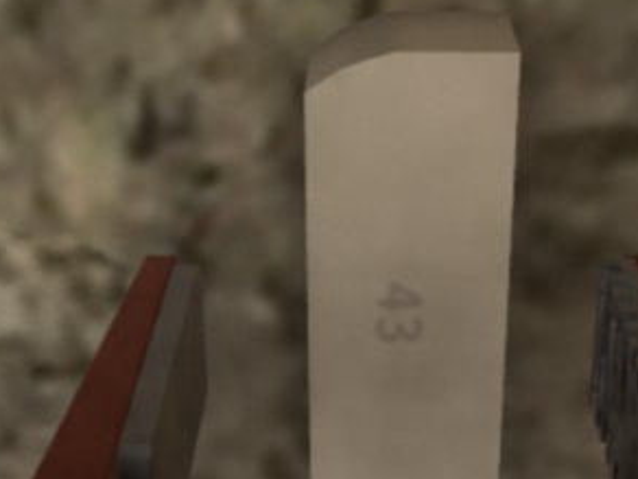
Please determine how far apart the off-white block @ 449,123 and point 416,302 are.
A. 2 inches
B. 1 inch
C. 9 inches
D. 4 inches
B
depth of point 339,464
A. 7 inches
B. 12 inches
A
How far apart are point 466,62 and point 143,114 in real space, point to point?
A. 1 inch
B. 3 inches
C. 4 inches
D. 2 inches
D
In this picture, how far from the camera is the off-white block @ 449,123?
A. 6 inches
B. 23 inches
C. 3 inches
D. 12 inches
A
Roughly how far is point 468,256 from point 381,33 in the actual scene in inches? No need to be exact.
1 inch.
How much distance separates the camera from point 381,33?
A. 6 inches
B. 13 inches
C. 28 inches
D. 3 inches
A
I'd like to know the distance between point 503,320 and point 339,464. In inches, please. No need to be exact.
1 inch.
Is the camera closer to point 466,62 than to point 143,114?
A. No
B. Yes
B
